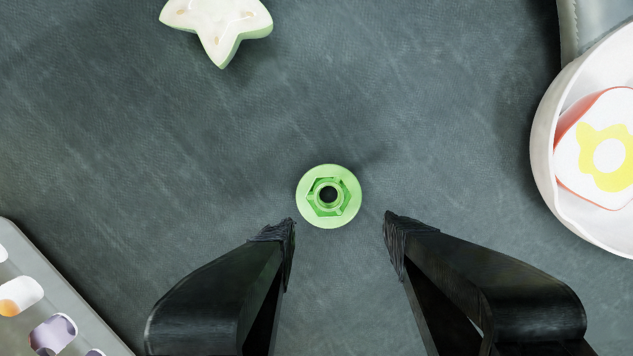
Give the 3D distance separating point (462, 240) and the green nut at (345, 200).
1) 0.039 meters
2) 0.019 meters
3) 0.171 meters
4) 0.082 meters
4) 0.082 meters
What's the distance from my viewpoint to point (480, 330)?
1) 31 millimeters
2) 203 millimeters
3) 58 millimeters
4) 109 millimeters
2) 203 millimeters
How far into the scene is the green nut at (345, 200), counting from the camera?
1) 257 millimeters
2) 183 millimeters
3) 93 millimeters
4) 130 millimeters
2) 183 millimeters
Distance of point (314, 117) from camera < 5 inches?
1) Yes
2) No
2) No
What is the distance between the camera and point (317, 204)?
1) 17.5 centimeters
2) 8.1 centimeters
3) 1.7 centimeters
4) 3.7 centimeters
1) 17.5 centimeters
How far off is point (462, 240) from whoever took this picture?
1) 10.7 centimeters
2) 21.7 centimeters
1) 10.7 centimeters
